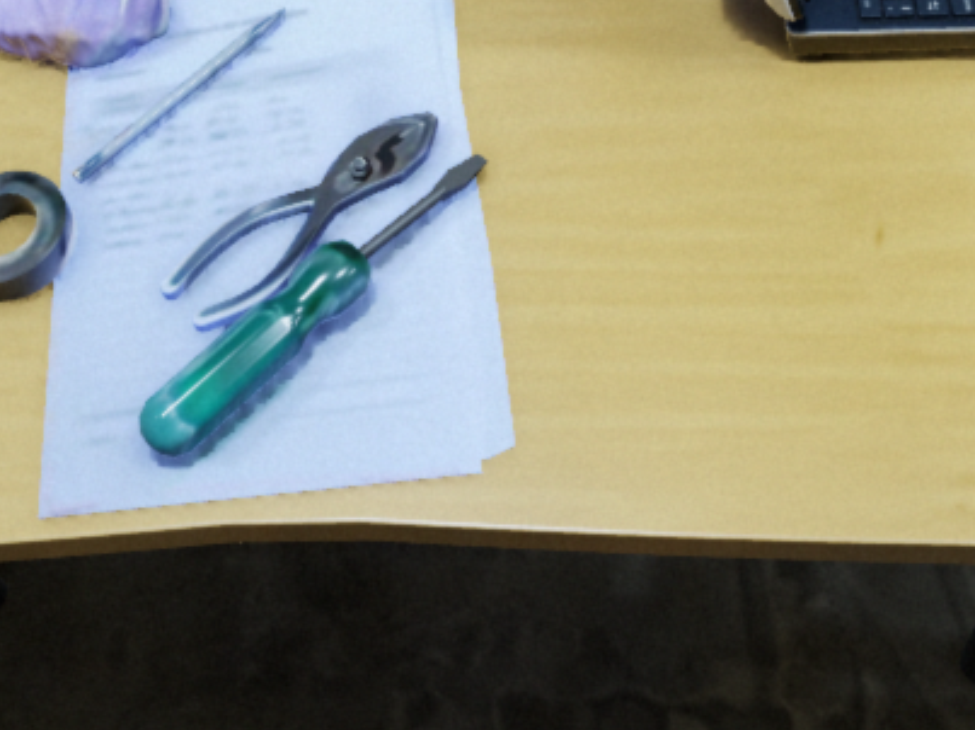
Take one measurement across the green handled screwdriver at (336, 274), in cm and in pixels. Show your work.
Physical size ≈ 20.9 cm
Edges: (148, 444), (465, 159)
Size in pixels = sqrt((465 - 148)^2 + (444 - 159)^2) = 426 px
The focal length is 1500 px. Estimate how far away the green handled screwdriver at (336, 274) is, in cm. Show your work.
Depth = focal length * physical size / size in pixels = 1500 * 20.9 / 426 = 73.6 cm
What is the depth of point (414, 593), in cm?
141.6
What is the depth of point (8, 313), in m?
0.743
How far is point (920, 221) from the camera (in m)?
0.691
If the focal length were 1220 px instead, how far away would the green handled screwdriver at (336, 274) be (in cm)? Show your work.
Depth = focal length * physical size / size in pixels = 1220 * 20.9 / 426 = 59.9 cm
